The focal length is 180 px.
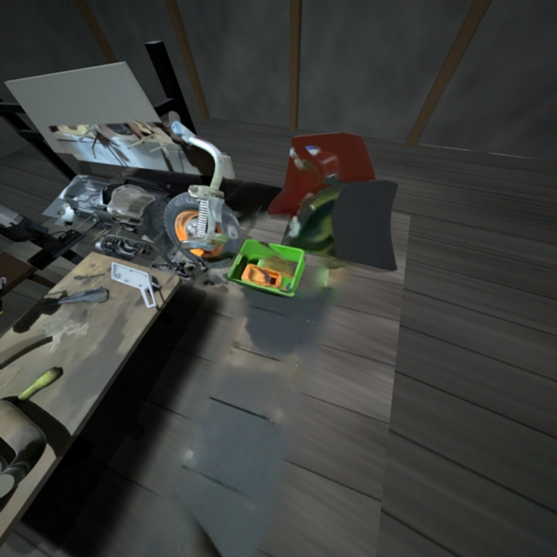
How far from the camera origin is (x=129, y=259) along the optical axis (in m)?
0.883

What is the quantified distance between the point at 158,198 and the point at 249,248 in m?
0.521

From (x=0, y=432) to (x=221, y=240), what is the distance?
2.379 ft

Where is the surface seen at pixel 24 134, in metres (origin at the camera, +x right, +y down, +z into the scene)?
(-1.366, -0.776, 0.960)

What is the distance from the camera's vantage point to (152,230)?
934 millimetres

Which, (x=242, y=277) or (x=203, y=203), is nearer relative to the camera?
(x=203, y=203)

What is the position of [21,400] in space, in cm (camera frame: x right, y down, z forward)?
(-68.7, 32.5, 47.8)

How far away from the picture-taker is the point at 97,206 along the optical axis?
965mm

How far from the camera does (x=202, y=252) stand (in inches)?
37.30

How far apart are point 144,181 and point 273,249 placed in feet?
2.463

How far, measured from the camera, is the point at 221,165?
0.648 metres

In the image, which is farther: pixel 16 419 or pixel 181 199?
pixel 181 199

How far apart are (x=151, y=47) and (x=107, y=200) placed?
1.966 ft

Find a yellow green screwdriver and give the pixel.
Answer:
[50,373]

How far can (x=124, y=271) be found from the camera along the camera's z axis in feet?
2.217

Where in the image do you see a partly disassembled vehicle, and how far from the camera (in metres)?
[208,236], 0.762 metres

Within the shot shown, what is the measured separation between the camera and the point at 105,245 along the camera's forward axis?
0.806 meters

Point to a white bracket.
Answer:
[119, 271]

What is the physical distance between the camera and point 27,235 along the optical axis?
0.666m
